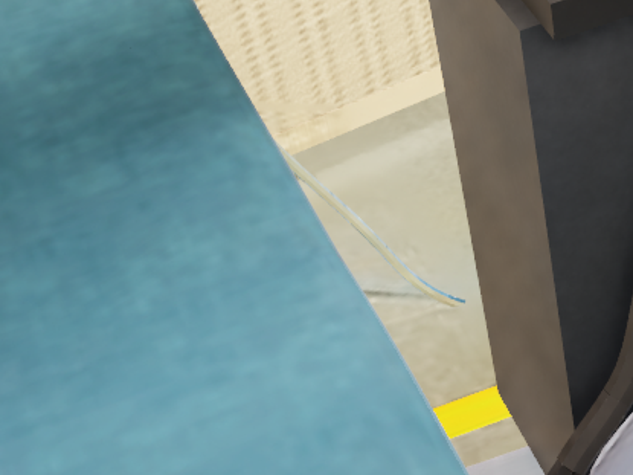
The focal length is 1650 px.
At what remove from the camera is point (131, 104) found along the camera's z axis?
2.306 feet

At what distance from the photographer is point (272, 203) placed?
24.94 inches

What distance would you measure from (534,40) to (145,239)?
190mm

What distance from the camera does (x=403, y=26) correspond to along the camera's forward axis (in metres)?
1.86

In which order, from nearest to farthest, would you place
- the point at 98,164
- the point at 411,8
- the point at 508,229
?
the point at 98,164
the point at 508,229
the point at 411,8

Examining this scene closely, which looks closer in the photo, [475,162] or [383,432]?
[383,432]

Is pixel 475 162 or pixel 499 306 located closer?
pixel 475 162

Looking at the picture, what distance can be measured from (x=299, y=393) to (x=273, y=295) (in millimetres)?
51

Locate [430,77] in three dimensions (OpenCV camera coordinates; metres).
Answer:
(0.133, -0.186, 1.917)

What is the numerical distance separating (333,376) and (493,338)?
43.4 cm

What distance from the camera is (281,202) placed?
633mm

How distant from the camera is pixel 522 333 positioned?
895mm

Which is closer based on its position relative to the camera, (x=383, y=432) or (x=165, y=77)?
(x=383, y=432)

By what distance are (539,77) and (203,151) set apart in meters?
0.15

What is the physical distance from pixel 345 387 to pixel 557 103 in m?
0.22

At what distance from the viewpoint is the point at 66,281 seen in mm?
622

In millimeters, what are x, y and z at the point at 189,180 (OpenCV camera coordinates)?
(-50, -22, 655)

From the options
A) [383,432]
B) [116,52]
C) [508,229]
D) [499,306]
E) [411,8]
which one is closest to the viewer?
[383,432]

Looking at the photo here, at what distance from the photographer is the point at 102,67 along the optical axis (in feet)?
2.39

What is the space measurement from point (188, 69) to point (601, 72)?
0.591 feet

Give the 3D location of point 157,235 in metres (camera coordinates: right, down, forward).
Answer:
(-0.060, -0.001, 0.632)

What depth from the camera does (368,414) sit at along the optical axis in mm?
541

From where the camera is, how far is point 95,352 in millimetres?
589
